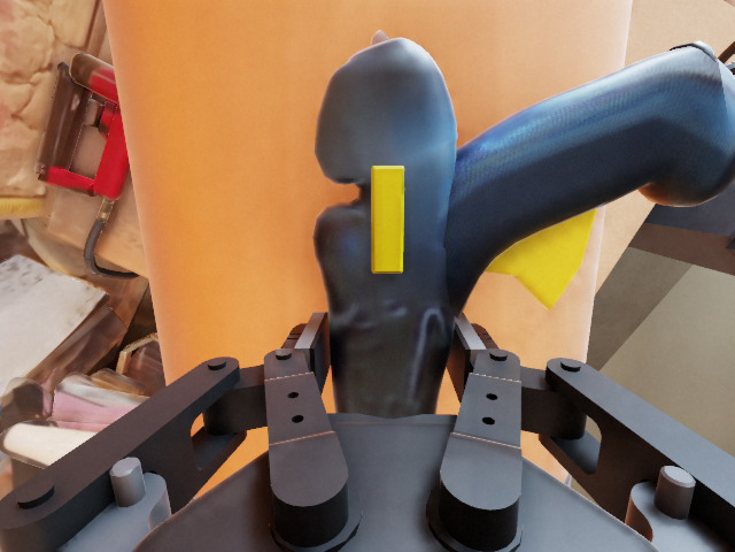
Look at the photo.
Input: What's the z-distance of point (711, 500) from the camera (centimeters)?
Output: 6.4 centimeters.
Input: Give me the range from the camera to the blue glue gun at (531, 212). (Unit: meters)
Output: 0.120 meters.
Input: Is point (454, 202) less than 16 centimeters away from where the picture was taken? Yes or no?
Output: Yes.
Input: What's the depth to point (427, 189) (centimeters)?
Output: 11.4 centimeters.
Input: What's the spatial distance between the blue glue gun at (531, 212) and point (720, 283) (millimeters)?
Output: 1781 millimeters.
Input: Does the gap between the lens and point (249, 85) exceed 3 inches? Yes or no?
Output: Yes.
